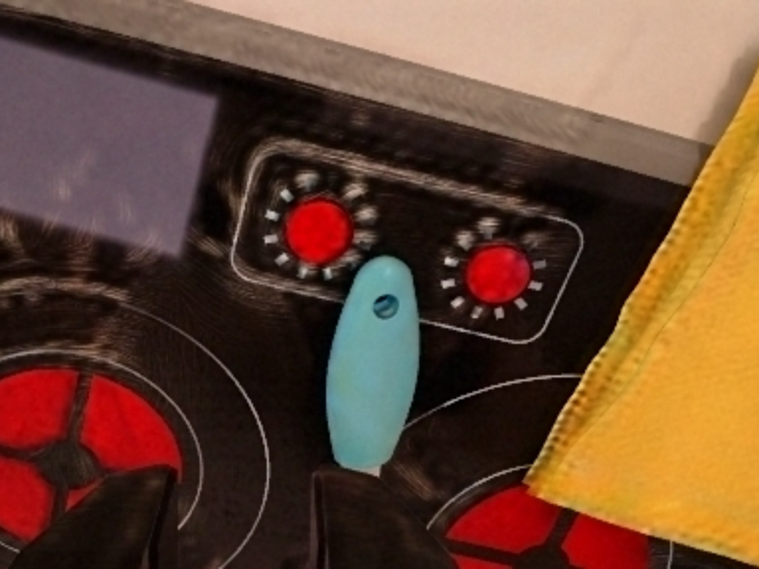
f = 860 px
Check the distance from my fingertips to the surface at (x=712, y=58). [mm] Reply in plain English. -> The straight-line distance between the gripper tips and the surface at (x=712, y=58) is 118 millimeters.
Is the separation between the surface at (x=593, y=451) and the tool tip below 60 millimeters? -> no
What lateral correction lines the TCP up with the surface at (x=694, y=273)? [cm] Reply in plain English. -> Compared with the fingertips, the surface at (x=694, y=273) sits off to the side by 8.5 centimeters to the right.
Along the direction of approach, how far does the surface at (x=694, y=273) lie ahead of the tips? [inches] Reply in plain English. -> Along where the gripper points, the separation between its tips and the surface at (x=694, y=273) is 1.2 inches.
